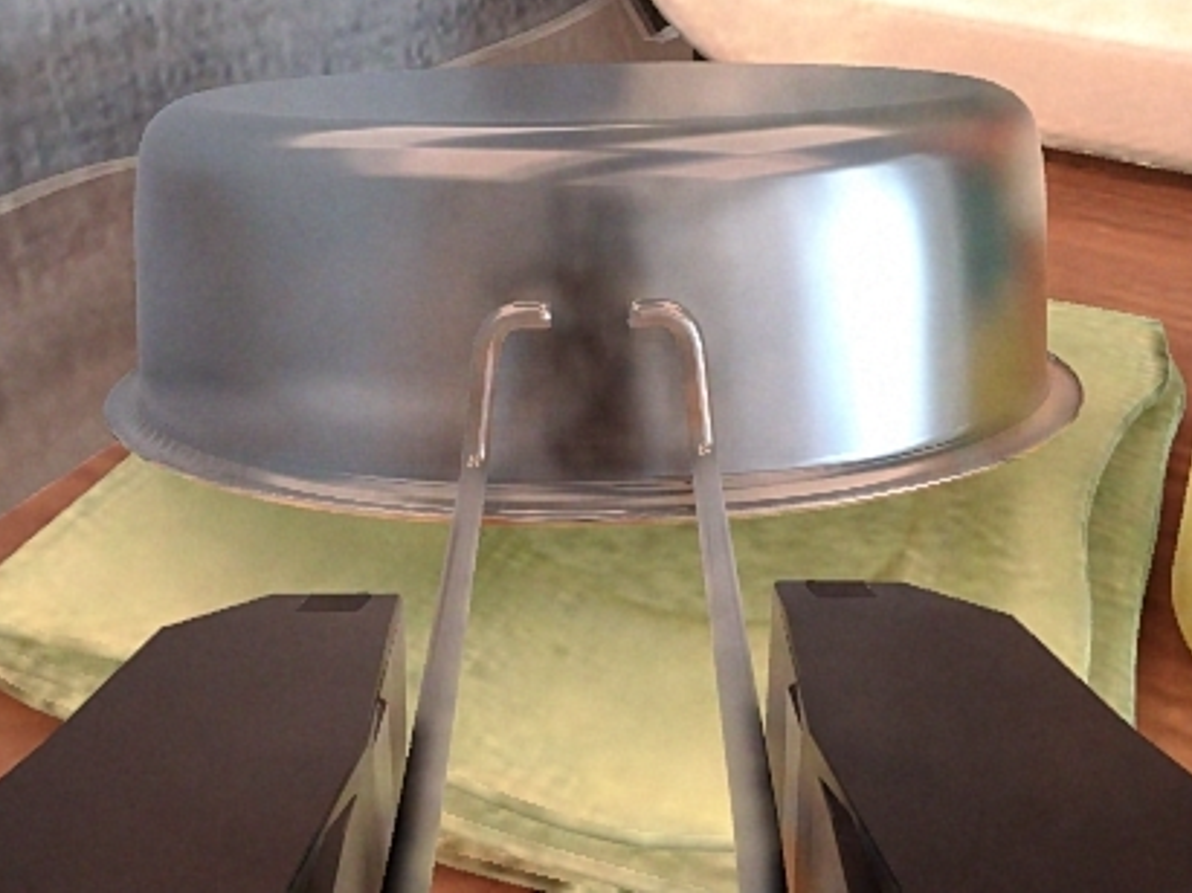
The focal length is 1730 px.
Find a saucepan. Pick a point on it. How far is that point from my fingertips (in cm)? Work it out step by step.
Where the fingertips would meet: at (585, 740), depth ~ 9.2 cm
Saucepan: at (770, 314), depth ~ 13.5 cm
Ahead = object depth - fingertip depth = 13.5 - 9.2 = 4.3 cm
Right of the fingertips ~ 1.5 cm
Down from the fingertips ~ -2.3 cm
Distance = sqrt(ahead**2 + right**2 + down**2) = sqrt(4.3**2 + 1.5**2 + (-2.3)**2) = 5.1 cm
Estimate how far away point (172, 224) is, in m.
0.150
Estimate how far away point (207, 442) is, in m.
0.149
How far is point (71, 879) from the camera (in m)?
0.061
